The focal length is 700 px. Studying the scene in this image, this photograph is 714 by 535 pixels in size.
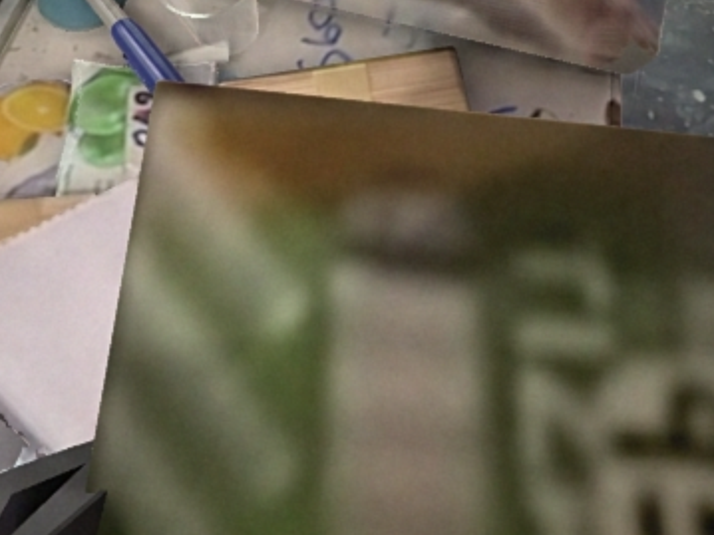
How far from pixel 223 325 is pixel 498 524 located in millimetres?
32

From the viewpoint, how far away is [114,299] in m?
0.291

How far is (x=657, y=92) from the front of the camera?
4.253 ft

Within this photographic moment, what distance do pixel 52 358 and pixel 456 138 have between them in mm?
251

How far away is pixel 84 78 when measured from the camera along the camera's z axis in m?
0.320

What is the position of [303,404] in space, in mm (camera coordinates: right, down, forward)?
(-5, 13, 71)

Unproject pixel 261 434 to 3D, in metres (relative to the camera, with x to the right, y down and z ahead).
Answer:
(-0.009, 0.015, 0.071)

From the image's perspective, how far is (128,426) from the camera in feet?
0.235

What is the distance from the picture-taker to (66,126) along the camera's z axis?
1.040 ft

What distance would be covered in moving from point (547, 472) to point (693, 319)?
22 mm

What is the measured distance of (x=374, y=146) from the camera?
3.09 inches

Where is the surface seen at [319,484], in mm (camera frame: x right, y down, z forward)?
(-3, 20, 69)

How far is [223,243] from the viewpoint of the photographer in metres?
0.076

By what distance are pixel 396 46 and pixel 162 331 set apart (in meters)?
0.295

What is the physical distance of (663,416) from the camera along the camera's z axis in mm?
69

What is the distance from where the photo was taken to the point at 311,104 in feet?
0.264
